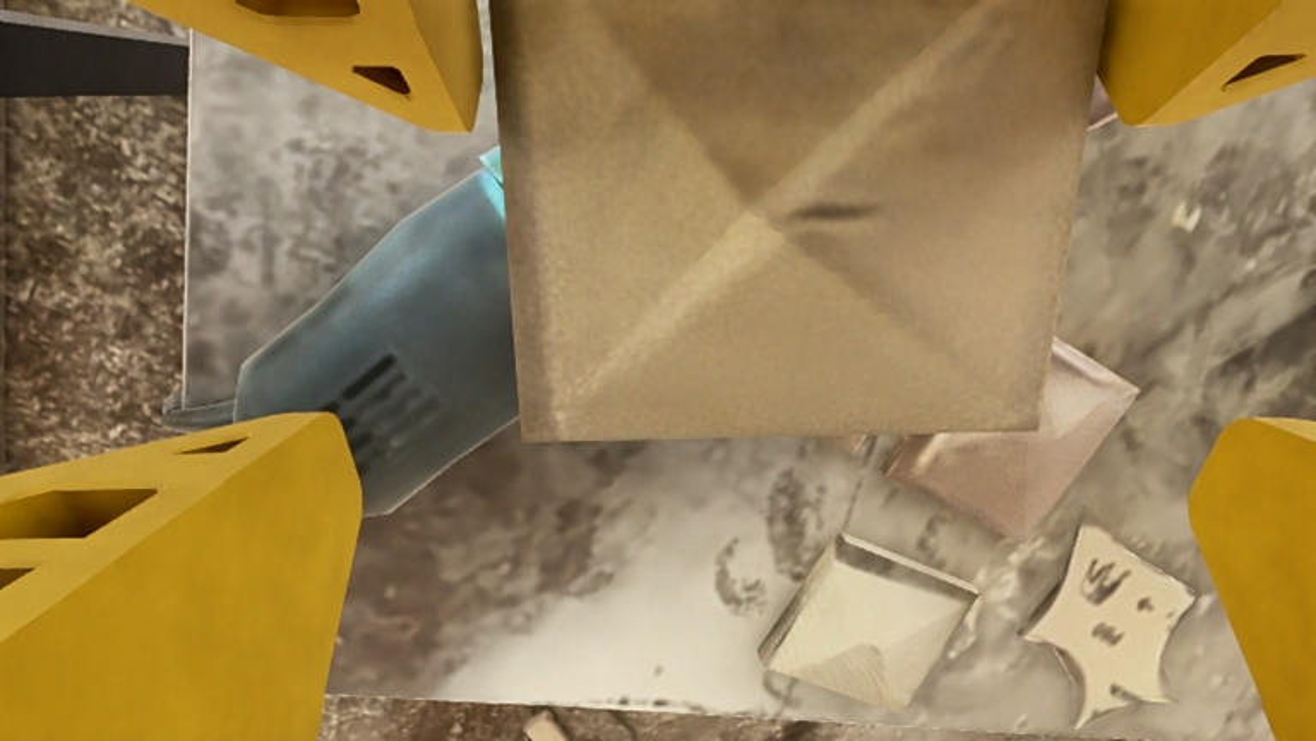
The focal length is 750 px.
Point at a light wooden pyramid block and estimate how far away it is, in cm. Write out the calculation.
Location: (891, 630)
Endpoints: (825, 687), (909, 559)
Apparent span = sqrt((909 - 825)^2 + (687 - 559)^2) = 153 px
Real span ≈ 6.4 cm
Depth = focal length * real span / apparent span = 750 * 6.4 / 153 = 31.4 cm
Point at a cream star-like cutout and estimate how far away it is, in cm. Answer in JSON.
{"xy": [1116, 662], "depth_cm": 34.2}
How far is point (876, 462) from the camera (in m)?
0.289
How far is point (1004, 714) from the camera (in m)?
0.347
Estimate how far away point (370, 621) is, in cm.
27.7
